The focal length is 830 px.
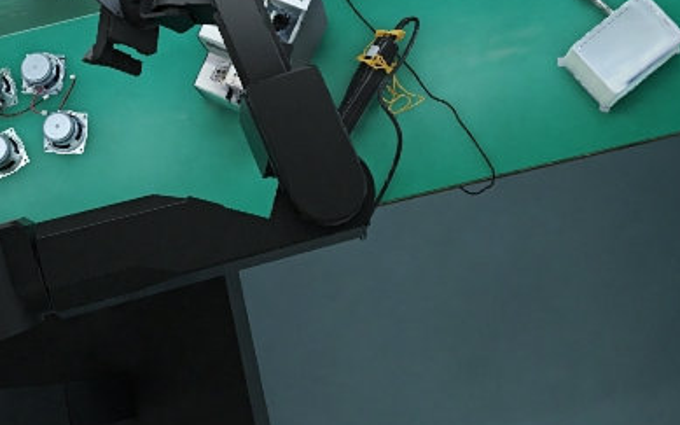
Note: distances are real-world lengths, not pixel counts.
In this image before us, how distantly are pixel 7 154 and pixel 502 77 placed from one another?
73.6 centimetres

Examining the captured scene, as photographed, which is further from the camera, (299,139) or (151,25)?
(151,25)

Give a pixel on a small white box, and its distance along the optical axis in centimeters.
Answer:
(596, 65), 116.6 centimeters

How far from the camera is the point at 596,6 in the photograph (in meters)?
1.232

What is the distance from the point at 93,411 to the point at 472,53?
87.5cm

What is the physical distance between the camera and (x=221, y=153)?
4.026ft

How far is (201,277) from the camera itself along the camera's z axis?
0.848 metres

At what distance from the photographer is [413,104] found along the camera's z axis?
1.225m

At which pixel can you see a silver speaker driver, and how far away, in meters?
[65, 126], 1.210 meters

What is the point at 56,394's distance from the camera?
1.296 metres

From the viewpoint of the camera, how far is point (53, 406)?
127.2 cm

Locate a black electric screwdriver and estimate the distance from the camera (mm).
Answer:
(360, 100), 1186 mm

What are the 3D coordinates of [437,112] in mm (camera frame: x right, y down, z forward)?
(144, -147, 1221)

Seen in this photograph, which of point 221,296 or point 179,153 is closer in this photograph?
point 179,153

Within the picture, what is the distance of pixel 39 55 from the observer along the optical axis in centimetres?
123.2

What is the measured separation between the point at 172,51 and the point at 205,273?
536 millimetres

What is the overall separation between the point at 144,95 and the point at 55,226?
0.483m

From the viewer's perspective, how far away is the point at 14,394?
45.29 inches

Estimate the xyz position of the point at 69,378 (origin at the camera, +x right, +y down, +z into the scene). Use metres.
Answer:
(-0.551, 0.338, 1.682)

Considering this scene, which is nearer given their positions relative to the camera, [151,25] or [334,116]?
[334,116]
